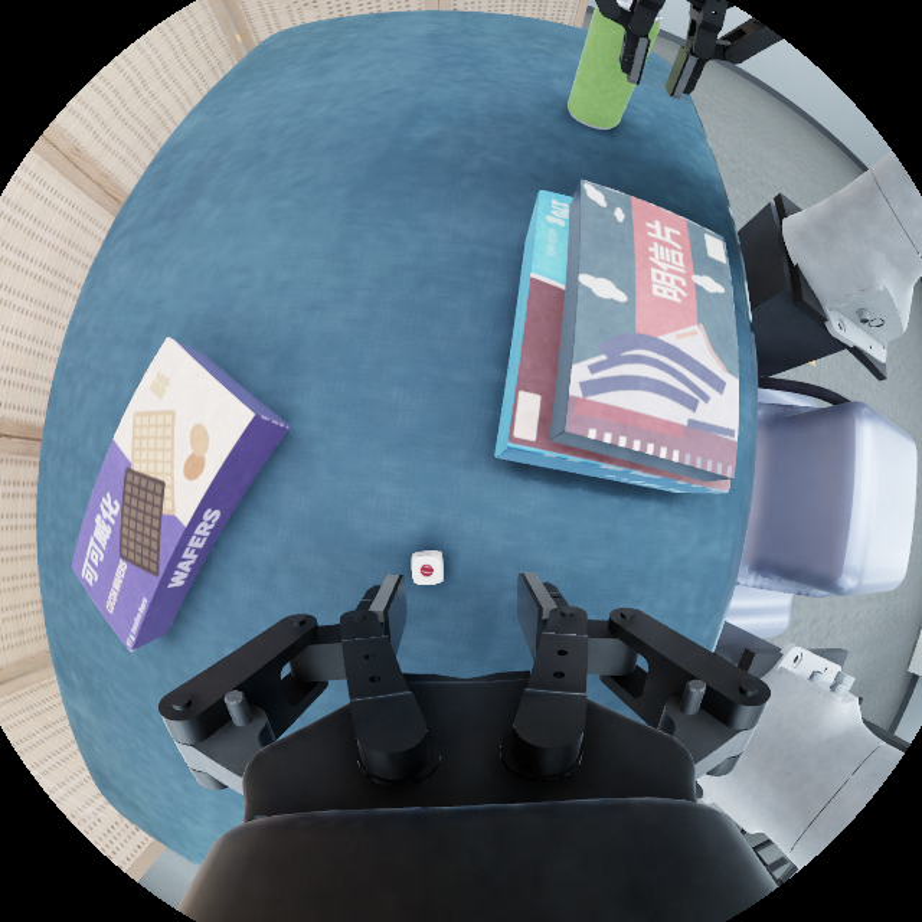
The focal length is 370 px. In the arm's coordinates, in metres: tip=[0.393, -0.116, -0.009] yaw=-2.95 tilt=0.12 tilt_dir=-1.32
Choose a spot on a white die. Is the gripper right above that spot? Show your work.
White die: at (424, 564)
Where the gripper would land: (460, 560)
Offset right in the image ≈ -0.020 m
Offset up in the image ≈ 0.002 m
Image right, in the arm's axes = (cos(yaw), sin(yaw)) = (cos(-2.95), sin(-2.95)) = (-0.982, -0.190)
Image up, in the arm's axes = (-sin(yaw), cos(yaw)) = (0.190, -0.982)
Move = offset right × image right + offset up × image up = -0.020 × (-0.982, -0.190) + 0.002 × (0.190, -0.982) = (0.020, 0.002) m
Target = tip + move = (0.393, -0.116) + (0.020, 0.002) = (0.413, -0.114) m
Length of the move = √(0.020² + 0.002²) = 0.02010 m
Lined up (within 0.02 m)? 0.02010 ≥ 0.02, so no
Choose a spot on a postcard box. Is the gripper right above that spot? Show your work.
Postcard box: at (673, 320)
Where the gripper would land: (460, 560)
Offset right in the image ≈ 0.104 m
Offset up in the image ≈ 0.122 m
Image right, in the arm's axes = (cos(yaw), sin(yaw)) = (cos(-2.95), sin(-2.95)) = (-0.982, -0.190)
Image up, in the arm's axes = (-sin(yaw), cos(yaw)) = (0.190, -0.982)
Move = offset right × image right + offset up × image up = 0.104 × (-0.982, -0.190) + 0.122 × (0.190, -0.982) = (-0.079, -0.140) m
Target = tip + move = (0.393, -0.116) + (-0.079, -0.140) = (0.314, -0.256) m
Length of the move = √((-0.079)² + (-0.140)²) = 0.161 m
Lined up (within 0.02 m)? 0.161 ≥ 0.02, so no
